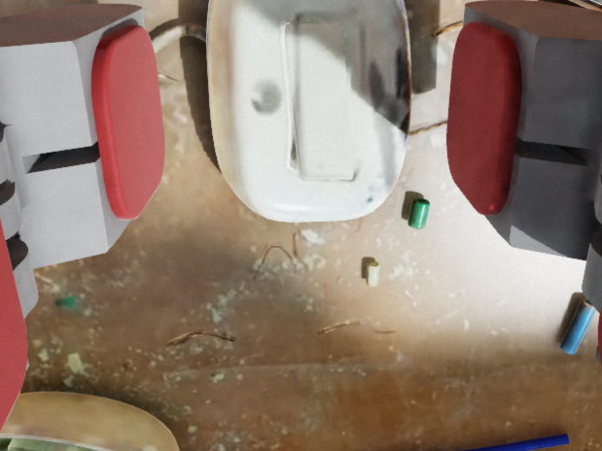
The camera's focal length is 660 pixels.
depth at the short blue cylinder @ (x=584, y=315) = 189 mm
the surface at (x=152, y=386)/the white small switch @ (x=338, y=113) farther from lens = The surface at (x=152, y=386)
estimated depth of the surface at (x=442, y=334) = 195 mm
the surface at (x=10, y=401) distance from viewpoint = 72 mm
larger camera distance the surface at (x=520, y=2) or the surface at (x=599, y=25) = The surface at (x=520, y=2)
